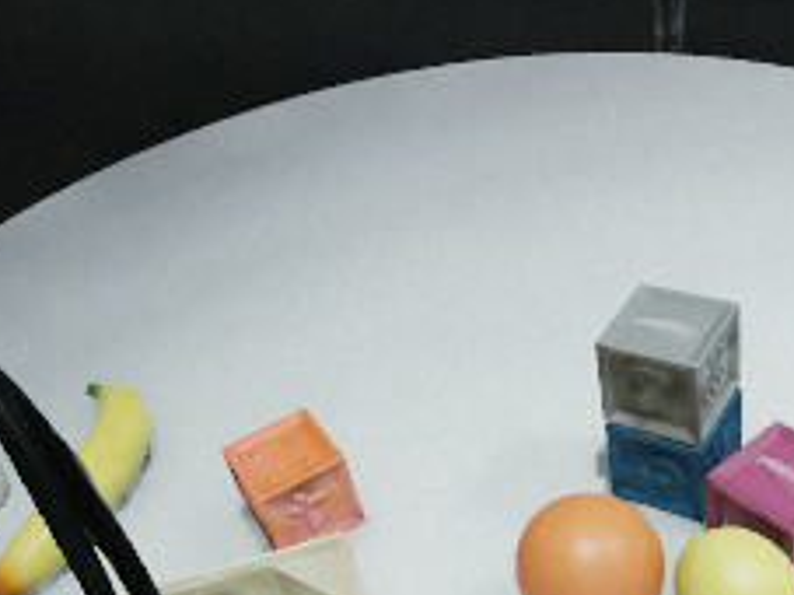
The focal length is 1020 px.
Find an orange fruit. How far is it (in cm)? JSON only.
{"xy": [589, 551], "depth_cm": 45.2}
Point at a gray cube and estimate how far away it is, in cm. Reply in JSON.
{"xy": [645, 376], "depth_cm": 50.0}
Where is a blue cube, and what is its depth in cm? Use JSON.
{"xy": [648, 463], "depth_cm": 53.4}
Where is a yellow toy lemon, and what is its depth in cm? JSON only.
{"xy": [736, 582], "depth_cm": 44.7}
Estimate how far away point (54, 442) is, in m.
0.15
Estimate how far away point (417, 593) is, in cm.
53.8
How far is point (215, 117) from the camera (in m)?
1.22
